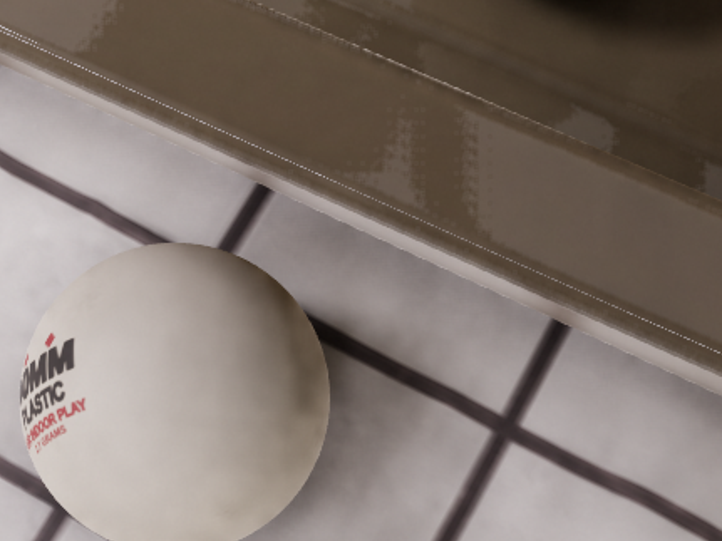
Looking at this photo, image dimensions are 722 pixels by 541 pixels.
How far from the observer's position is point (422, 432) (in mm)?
240

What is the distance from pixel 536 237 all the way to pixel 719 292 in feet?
0.054

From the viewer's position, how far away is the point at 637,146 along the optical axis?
0.255 meters

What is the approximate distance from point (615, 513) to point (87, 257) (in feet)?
0.274

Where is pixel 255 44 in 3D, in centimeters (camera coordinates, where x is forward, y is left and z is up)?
(15.8, 1.0, 2.1)

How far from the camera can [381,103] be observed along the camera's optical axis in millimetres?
156

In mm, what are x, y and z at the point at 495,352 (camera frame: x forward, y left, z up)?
(245, -19, -12)

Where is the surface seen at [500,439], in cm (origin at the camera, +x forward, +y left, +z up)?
(24.0, -1.9, -2.4)

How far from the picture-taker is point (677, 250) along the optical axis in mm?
152

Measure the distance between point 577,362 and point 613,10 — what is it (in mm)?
56

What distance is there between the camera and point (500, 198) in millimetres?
153

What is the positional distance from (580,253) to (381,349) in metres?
0.096

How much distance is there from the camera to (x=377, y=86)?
0.157m

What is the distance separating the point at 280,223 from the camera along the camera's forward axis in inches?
9.91

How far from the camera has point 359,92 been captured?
6.17 inches

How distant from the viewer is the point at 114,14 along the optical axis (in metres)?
0.160
